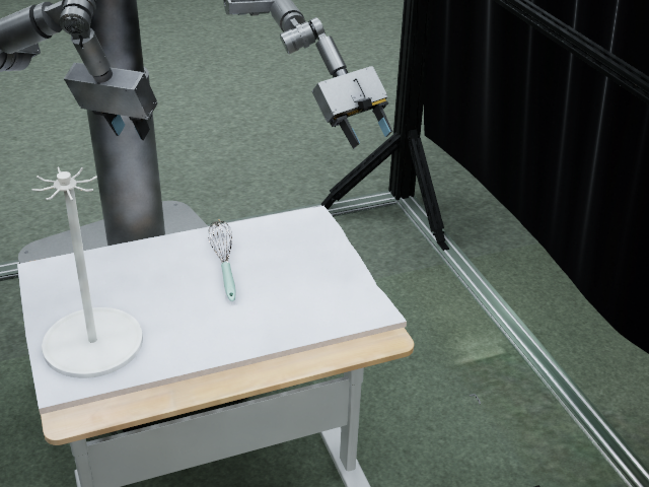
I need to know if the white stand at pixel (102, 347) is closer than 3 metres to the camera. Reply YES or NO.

YES.

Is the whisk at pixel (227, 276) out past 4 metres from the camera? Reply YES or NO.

NO.

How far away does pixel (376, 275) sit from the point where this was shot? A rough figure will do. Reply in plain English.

Roughly 3.1 metres.

